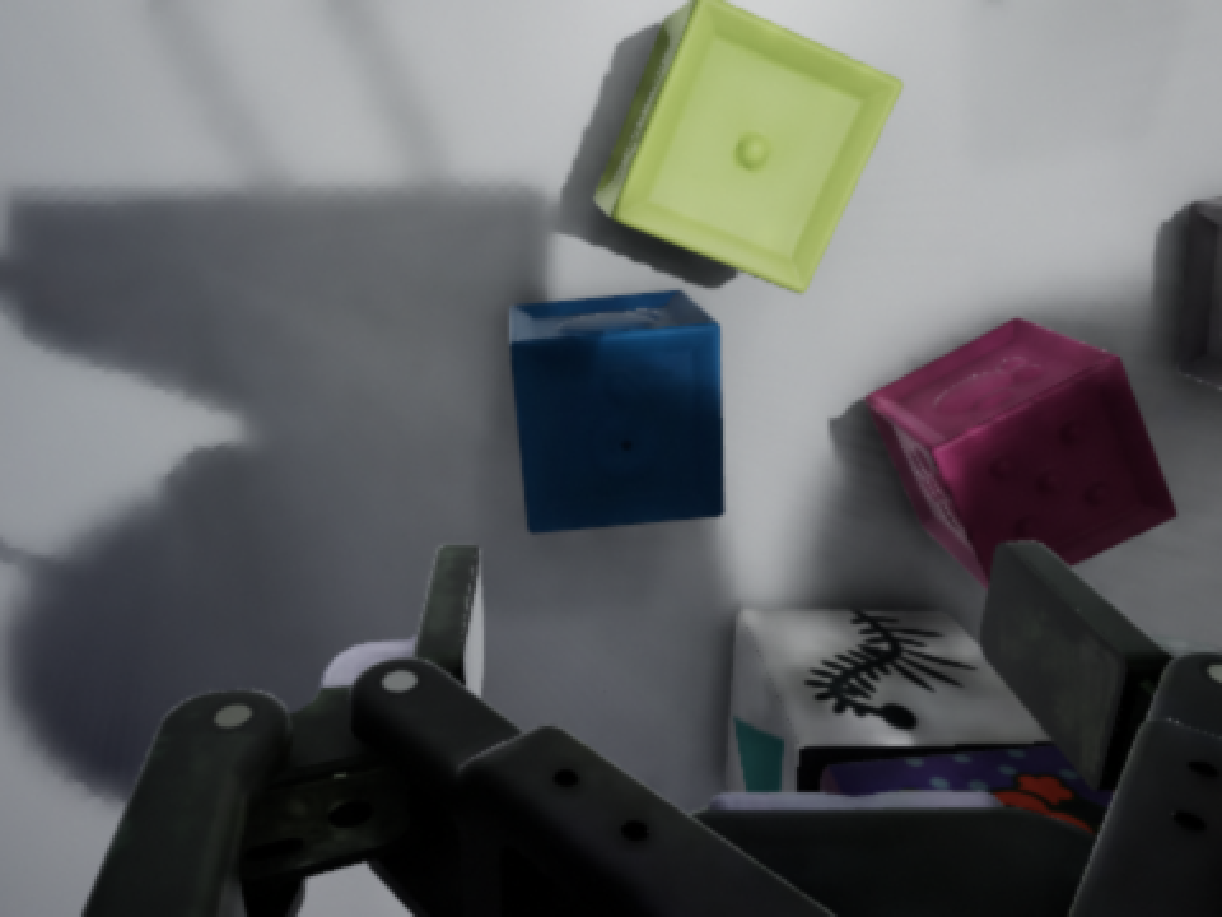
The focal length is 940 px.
* **the blue cube at pixel (x=584, y=462) breadth:** 2.1 in
* **distance the yellow green cube at pixel (x=800, y=115) to the pink cube at pixel (x=966, y=439):** 3.8 in
* **depth to the yellow green cube at pixel (x=800, y=115):** 8.9 in
* **range to the blue cube at pixel (x=584, y=462):** 10.0 in
